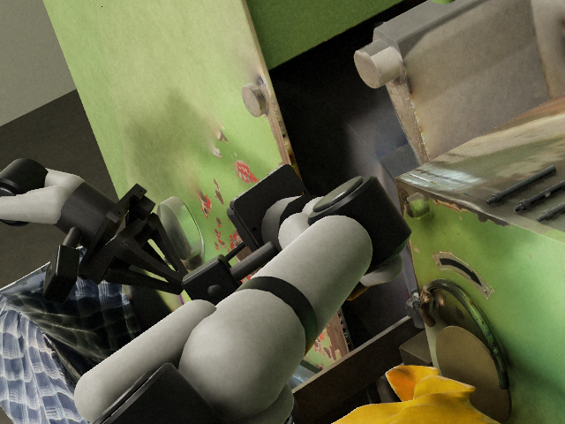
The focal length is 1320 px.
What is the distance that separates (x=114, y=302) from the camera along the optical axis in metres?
1.634

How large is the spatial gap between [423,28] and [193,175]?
407 millimetres

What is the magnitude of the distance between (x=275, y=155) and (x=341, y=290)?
448mm

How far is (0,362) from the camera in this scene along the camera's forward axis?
157.1 centimetres

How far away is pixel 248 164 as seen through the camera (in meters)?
1.425

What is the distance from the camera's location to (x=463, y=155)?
4.043 feet

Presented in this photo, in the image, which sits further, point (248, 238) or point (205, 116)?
point (205, 116)

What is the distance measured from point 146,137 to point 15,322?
0.287m

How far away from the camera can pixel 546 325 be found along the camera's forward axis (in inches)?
43.62

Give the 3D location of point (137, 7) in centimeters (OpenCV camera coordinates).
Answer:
(-16.2, -22.8, 147.5)

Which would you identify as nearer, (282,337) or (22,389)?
(282,337)

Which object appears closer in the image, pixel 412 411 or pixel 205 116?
pixel 412 411

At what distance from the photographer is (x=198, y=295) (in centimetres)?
112.9

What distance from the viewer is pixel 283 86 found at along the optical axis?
148.9cm

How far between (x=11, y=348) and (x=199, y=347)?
78.6 centimetres

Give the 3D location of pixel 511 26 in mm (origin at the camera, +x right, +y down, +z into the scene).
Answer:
(232, -188, 1338)

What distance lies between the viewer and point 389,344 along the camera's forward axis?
4.418ft
